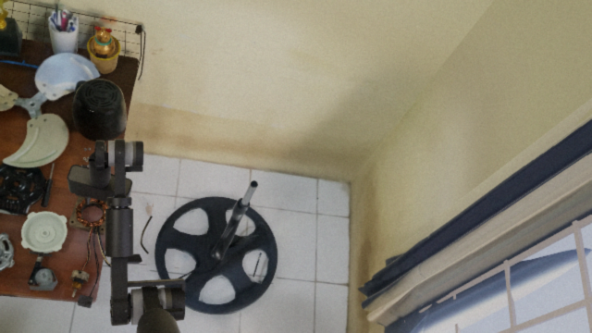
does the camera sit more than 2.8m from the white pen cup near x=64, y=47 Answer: No.
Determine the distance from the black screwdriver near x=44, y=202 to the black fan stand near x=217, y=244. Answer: Approximately 0.77m.
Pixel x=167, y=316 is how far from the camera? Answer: Approximately 1.24m.
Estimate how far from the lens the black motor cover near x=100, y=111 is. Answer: Approximately 1.68m.
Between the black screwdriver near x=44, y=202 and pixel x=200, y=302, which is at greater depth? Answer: Pixel x=200, y=302.
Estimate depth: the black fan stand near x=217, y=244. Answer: Approximately 2.30m.
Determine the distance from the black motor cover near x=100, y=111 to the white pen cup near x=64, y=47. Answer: Approximately 0.29m.
